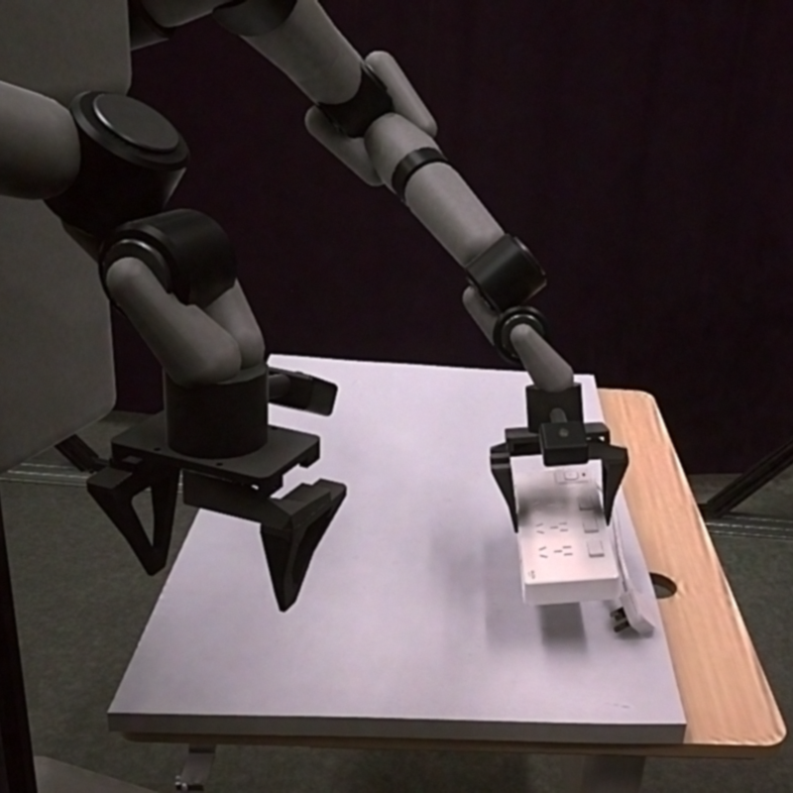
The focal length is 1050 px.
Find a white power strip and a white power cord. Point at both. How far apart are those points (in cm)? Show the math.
White power strip: at (556, 571), depth: about 97.1 cm
White power cord: at (639, 611), depth: about 101.3 cm
Gap in the image plane: about 9.3 cm
Depth gap = 101.3 - 97.1 = 4.2 cm
Distance = sqrt(gap in the image plane^2 + depth gap^2) = sqrt(9.3^2 + 4.2^2) = 10.2 cm
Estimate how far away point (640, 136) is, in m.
2.317
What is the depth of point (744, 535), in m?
2.504
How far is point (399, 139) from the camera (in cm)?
109.2
